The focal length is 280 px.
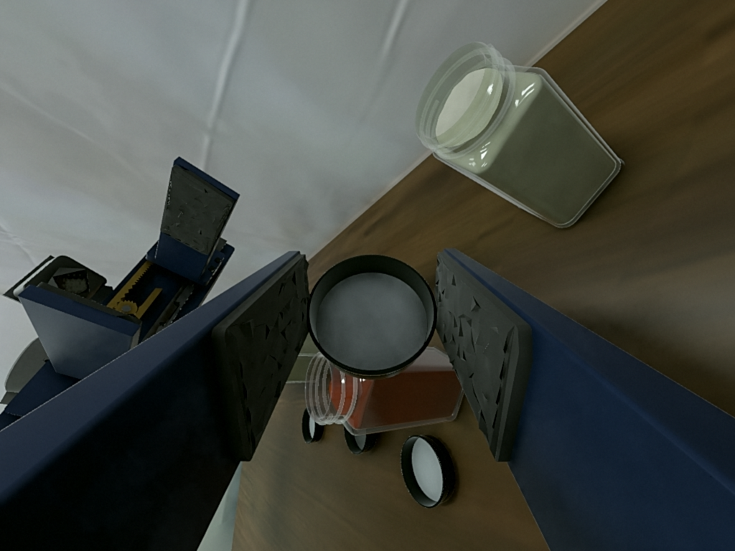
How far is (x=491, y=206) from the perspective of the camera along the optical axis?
196 millimetres

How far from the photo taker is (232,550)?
0.541 metres

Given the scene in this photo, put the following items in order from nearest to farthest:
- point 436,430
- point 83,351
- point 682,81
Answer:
point 83,351 < point 682,81 < point 436,430

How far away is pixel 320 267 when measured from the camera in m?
0.433

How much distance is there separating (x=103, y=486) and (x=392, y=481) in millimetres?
255

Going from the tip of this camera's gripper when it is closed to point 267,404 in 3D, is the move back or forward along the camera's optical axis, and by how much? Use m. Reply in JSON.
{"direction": "back", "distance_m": 0.036}

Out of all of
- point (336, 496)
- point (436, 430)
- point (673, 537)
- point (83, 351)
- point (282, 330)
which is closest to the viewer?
point (673, 537)

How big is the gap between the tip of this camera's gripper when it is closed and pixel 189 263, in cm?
13.7

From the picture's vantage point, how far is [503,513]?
0.503 feet

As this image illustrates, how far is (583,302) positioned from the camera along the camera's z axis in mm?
140

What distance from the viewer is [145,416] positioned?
2.8 centimetres

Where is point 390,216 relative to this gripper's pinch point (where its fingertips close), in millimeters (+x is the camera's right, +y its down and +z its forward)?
(23, -69, 208)

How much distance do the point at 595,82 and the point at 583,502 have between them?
0.689 feet

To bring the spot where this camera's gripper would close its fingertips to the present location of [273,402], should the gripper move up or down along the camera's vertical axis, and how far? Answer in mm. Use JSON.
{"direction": "down", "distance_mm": 22}

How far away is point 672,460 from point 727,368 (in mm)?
136

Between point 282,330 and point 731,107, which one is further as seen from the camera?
point 731,107

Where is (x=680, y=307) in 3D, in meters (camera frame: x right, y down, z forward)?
(0.128, 0.013, 0.113)

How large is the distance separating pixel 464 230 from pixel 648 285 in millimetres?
110

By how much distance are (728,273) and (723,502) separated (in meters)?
0.144

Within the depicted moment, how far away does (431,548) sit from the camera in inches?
7.32

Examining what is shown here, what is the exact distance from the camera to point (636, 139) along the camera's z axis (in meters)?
0.135

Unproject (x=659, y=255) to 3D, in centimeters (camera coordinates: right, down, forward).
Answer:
(12.8, -0.9, 12.1)

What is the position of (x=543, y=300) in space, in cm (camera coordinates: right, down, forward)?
(10.0, 1.4, 15.6)

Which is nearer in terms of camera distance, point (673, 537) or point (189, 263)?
point (673, 537)

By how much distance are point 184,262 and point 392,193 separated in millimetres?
210

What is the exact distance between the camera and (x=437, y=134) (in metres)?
0.122

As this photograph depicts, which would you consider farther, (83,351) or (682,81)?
(682,81)
